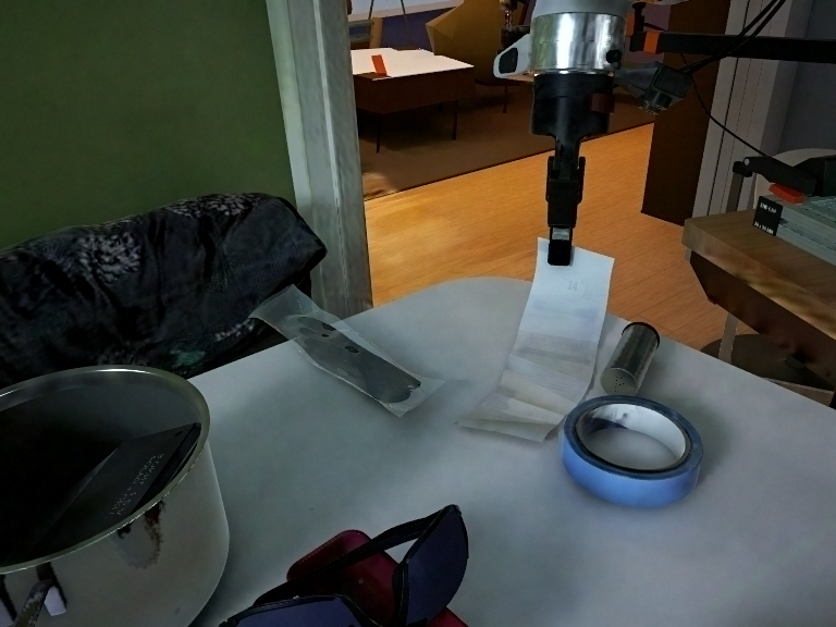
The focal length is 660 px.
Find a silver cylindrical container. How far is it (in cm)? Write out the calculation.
Location: (634, 342)
Endpoints: (612, 352), (647, 368)
Size in the image = √((647 − 612)² + (368 − 352)²) = 38 px
Actual size ≈ 3.1 cm
Distance = focal length × actual size ÷ size in the image = 660 × 3.1 ÷ 38 = 53.8 cm
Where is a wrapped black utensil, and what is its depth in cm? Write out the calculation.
Location: (304, 324)
Endpoints: (330, 373), (356, 333)
Size in the image = √((356 − 330)² + (373 − 333)²) = 48 px
Actual size ≈ 4.6 cm
Distance = focal length × actual size ÷ size in the image = 660 × 4.6 ÷ 48 = 63.2 cm
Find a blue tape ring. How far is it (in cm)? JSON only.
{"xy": [644, 415], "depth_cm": 50.8}
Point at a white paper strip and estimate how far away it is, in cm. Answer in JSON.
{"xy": [564, 309], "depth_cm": 66.1}
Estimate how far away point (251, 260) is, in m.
1.00
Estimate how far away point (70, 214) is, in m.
1.02
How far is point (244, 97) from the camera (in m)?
1.12
